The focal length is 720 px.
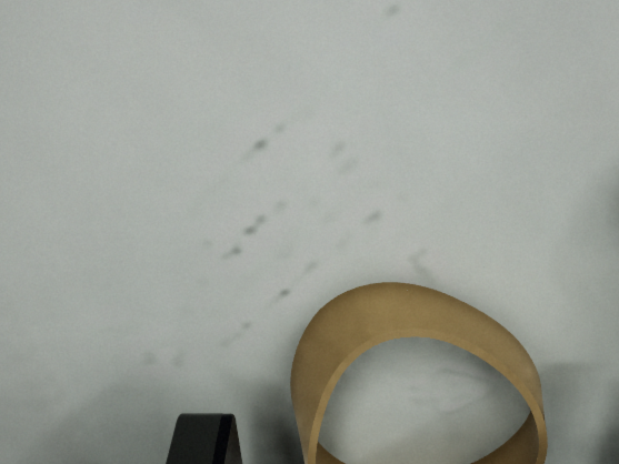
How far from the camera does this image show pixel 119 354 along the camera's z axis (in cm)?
10.9

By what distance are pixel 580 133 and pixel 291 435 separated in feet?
0.22

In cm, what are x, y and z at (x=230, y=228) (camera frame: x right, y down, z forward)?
(-1.0, -0.1, 9.5)

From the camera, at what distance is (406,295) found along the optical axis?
0.315 feet

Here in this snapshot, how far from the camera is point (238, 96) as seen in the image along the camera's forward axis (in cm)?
8.4

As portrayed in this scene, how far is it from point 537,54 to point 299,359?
0.05m

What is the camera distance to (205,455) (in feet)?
0.28

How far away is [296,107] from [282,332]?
1.40 inches

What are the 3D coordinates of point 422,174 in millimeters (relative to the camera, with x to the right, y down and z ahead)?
(14, -7, 89)

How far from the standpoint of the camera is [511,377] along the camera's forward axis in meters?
0.09

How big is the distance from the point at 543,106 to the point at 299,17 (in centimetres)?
3.0

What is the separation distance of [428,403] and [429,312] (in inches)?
1.00

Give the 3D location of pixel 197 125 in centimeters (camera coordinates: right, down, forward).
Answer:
(-1.3, -1.3, 8.7)

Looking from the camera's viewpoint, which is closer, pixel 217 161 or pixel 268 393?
pixel 217 161

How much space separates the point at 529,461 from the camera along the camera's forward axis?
0.10 m

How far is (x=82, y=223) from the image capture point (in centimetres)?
9.6

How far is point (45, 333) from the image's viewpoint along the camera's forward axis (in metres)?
0.11

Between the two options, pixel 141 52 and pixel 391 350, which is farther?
pixel 391 350

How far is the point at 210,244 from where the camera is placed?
0.318 feet

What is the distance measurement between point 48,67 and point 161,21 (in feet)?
0.05

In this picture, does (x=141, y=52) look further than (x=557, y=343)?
No
